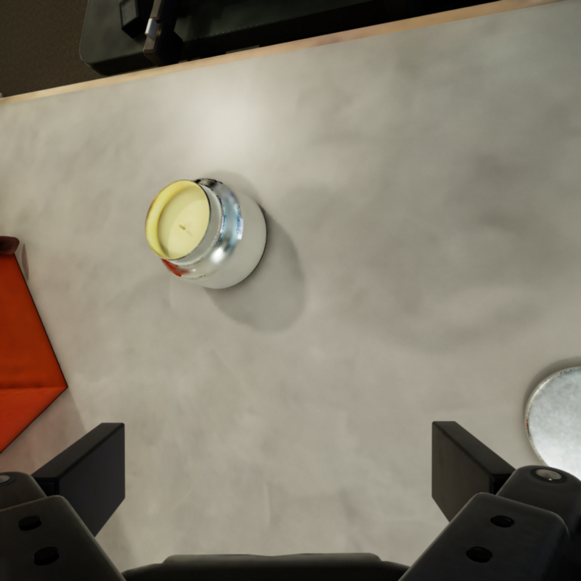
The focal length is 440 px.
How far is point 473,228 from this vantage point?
0.915ft

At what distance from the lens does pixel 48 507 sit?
0.061 meters

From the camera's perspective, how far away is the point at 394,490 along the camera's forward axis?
0.908 ft

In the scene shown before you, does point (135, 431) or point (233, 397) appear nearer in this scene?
point (233, 397)

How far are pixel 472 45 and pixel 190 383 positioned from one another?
32.0 cm

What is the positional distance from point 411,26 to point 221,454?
344 mm

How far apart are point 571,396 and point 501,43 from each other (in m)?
0.224

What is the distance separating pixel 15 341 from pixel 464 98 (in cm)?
42.4

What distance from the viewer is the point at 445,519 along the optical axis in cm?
26.2

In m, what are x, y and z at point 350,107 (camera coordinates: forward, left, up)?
(0.330, -0.045, 0.137)

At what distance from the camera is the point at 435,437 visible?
12.1 cm

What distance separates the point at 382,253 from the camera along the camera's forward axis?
303 millimetres

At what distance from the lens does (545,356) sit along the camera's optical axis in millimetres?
252

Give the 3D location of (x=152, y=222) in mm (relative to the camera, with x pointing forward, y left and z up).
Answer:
(326, 102, 50)

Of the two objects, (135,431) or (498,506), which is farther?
(135,431)

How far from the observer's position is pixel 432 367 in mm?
278

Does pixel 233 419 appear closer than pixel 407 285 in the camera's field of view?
No
